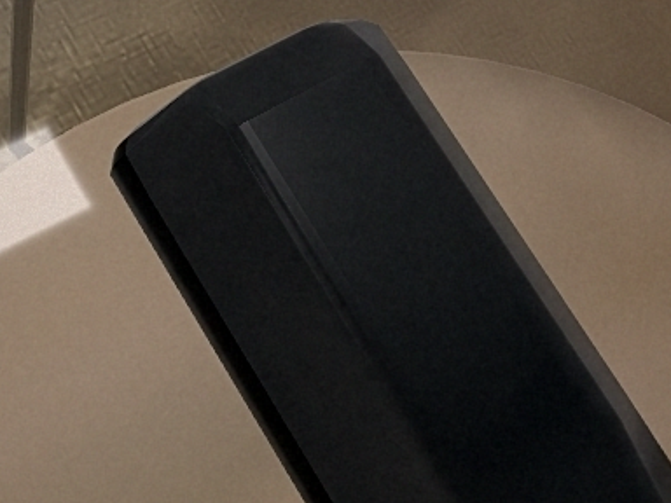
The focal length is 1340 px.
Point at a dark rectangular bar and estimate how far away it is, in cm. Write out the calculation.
Location: (484, 365)
Endpoints: (281, 464), (553, 285)
Span in pixels = √((553 - 281)² + (464 - 285)²) = 326 px
Actual span ≈ 4.3 cm
Depth = focal length × actual span / span in pixels = 1340 × 4.3 / 326 = 17.7 cm
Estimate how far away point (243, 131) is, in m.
0.17
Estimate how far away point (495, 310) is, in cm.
16.8
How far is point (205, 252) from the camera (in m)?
0.17
